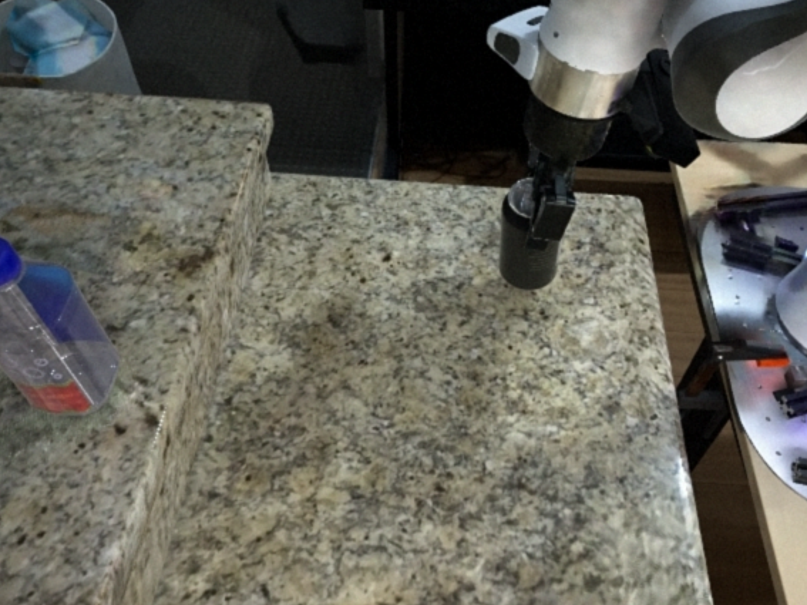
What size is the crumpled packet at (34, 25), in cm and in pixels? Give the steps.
Real span ≈ 21.5 cm
Edges: (10, 14), (78, 45)
Span in the image = sqrt((78 - 10)^2 + (45 - 14)^2) = 75 px
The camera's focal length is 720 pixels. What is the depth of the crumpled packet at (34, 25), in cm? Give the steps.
Distance = focal length * real span / span in the image = 720 * 21.5 / 75 = 206.4 cm
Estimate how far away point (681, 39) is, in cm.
49.1
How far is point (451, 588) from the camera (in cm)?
62.1
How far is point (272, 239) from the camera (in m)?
0.863
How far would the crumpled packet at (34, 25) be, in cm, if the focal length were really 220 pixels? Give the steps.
Distance = focal length * real span / span in the image = 220 * 21.5 / 75 = 63.1 cm
